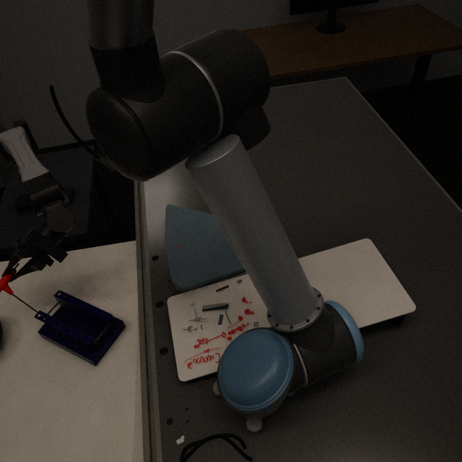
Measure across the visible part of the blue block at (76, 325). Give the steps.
Physical span: about 12.9 cm
Edges: (64, 349), (89, 303)
Span in the image = sqrt((89 - 64)^2 + (349 - 303)^2) = 52 px
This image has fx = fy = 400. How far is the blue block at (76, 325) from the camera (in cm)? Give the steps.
Depth = focal length * physical span / span in the image = 400 * 12.9 / 52 = 99.2 cm
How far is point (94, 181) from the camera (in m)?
1.758
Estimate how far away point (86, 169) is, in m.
1.570
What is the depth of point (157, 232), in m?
1.021
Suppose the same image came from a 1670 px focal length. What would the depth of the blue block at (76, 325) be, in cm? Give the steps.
Depth = focal length * physical span / span in the image = 1670 * 12.9 / 52 = 414.3 cm
